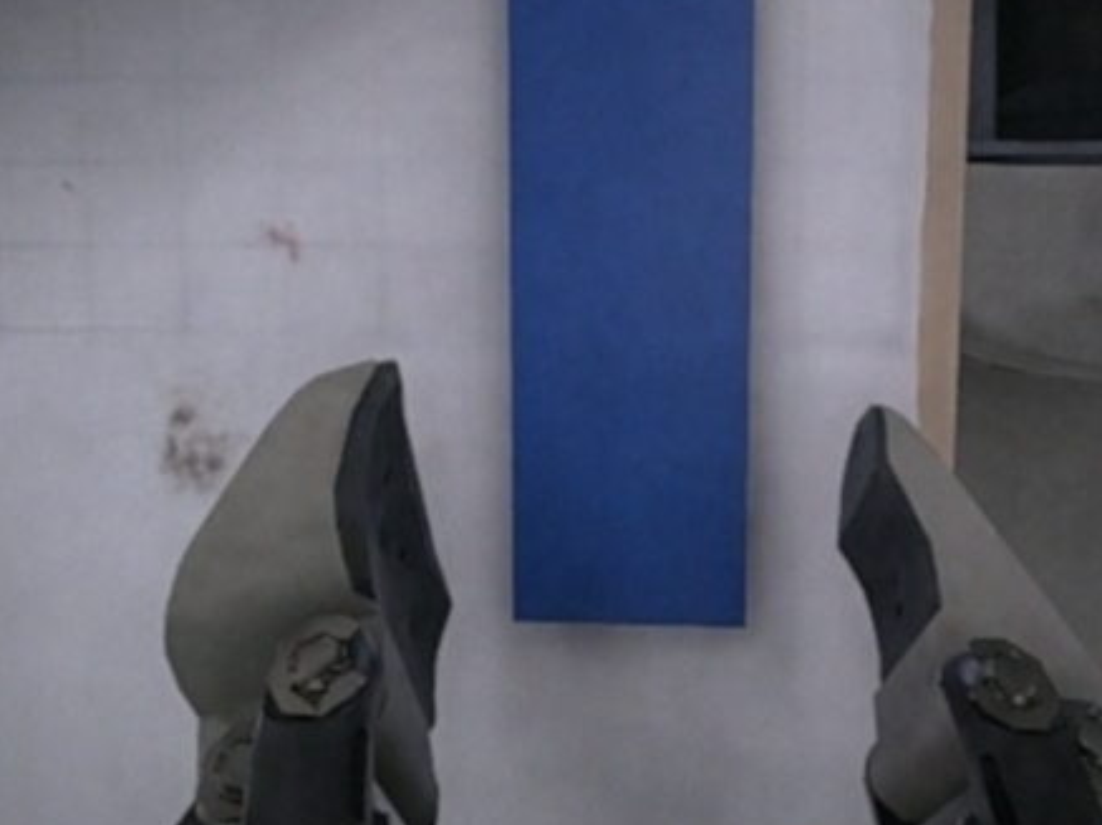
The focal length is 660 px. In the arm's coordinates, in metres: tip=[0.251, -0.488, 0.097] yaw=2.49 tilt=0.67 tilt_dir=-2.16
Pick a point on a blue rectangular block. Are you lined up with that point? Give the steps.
Blue rectangular block: at (603, 319)
Spot straight below the gripper: (634, 383)
Offset right in the image ~ -0.005 m
Offset up in the image ~ 0.014 m
Image right, in the arm's axes = (cos(yaw), sin(yaw)) = (cos(2.49), sin(2.49)) = (-0.795, 0.606)
Image up, in the arm's axes = (-sin(yaw), cos(yaw)) = (-0.606, -0.795)
Move = offset right * image right + offset up * image up = -0.005 * (-0.795, 0.606) + 0.014 * (-0.606, -0.795) = (-0.005, -0.014) m
New position = tip + move = (0.251, -0.488) + (-0.005, -0.014) = (0.246, -0.502) m
Length of the move = sqrt((-0.005)**2 + (-0.014)**2) = 0.015 m
Lined up (within 0.02 m)? 0.015 < 0.02, so yes
